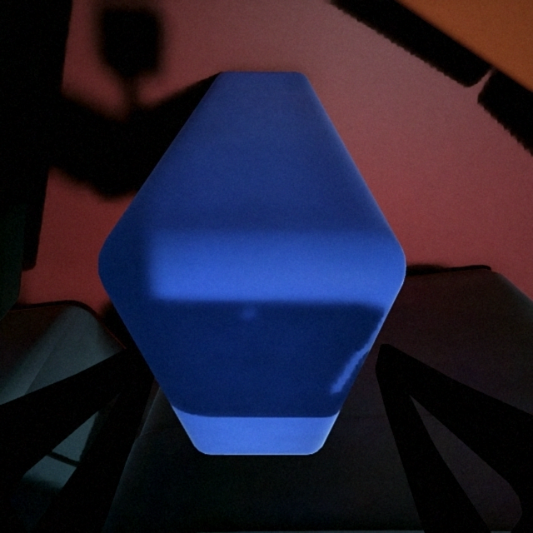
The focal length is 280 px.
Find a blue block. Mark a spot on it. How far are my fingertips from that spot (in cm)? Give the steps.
Where the fingertips would meet: at (266, 353), depth ~ 11.3 cm
Blue block: at (256, 326), depth ~ 7.0 cm
Ahead = object depth - fingertip depth = 7.0 - 11.3 = -4.3 cm
Right of the fingertips ~ -0.3 cm
Down from the fingertips ~ -2.0 cm
Straight-line distance = sqrt(ahead**2 + right**2 + down**2) = sqrt((-4.3)**2 + (-0.3)**2 + (-2.0)**2) = 4.8 cm
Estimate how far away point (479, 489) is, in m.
0.185
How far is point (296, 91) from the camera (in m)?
0.165
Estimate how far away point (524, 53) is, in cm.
16.3
